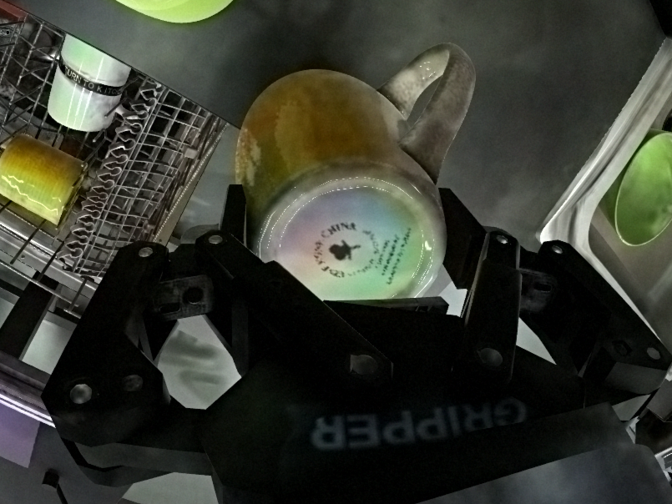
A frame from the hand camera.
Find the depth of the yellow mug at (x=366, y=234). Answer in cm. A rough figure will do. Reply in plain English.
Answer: About 14 centimetres from the camera.
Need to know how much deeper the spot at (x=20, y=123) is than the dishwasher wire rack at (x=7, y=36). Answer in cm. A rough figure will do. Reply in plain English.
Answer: Depth difference is 14 centimetres.
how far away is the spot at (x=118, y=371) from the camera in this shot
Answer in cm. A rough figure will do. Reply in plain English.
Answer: The depth is 7 centimetres.
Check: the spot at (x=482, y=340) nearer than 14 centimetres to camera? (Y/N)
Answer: Y
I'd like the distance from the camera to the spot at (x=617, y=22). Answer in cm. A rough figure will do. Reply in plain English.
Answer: The camera is 26 centimetres from the spot at (x=617, y=22).
